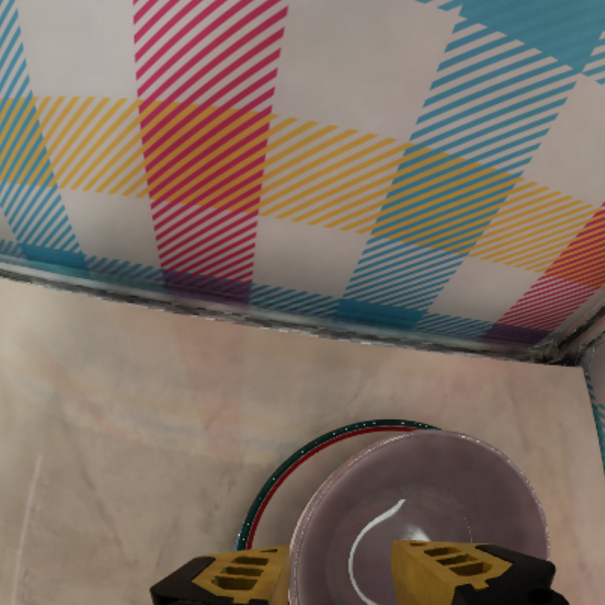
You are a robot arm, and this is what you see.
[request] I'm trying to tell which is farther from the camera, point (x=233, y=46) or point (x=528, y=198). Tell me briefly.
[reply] Looks like point (x=528, y=198).
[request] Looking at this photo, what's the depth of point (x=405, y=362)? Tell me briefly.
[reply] Somewhere near 317 mm.
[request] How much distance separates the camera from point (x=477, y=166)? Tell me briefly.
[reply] Around 229 mm.
